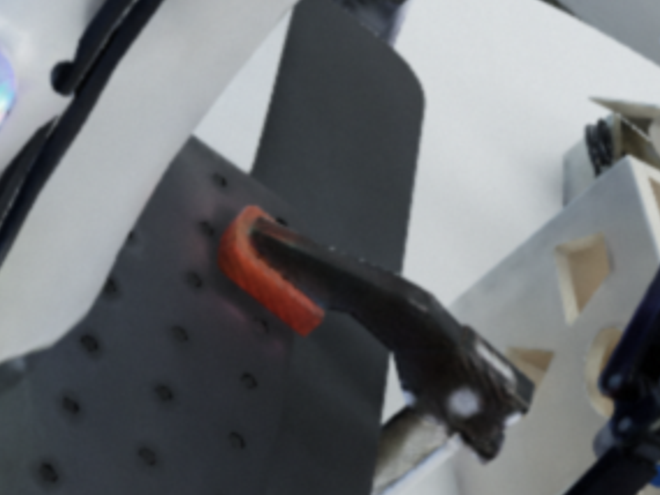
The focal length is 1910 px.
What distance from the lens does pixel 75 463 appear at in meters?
0.483

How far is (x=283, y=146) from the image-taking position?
66.3cm

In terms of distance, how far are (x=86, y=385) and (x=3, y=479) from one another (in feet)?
0.158

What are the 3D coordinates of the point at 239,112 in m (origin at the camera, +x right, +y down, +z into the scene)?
(-0.030, -0.045, 0.641)

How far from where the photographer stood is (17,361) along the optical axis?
0.492 meters

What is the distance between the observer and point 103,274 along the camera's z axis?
445 millimetres

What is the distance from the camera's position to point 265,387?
0.555 meters

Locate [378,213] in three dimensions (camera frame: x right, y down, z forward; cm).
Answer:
(1.7, -1.2, 67.8)

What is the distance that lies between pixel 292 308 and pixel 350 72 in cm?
17.3

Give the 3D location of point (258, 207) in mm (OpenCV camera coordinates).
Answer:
(-23, -13, 609)

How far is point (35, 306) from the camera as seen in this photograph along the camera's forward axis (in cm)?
42.0

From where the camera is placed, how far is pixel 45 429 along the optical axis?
0.484 m

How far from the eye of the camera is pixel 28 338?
0.427 metres

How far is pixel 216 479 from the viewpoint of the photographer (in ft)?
1.692
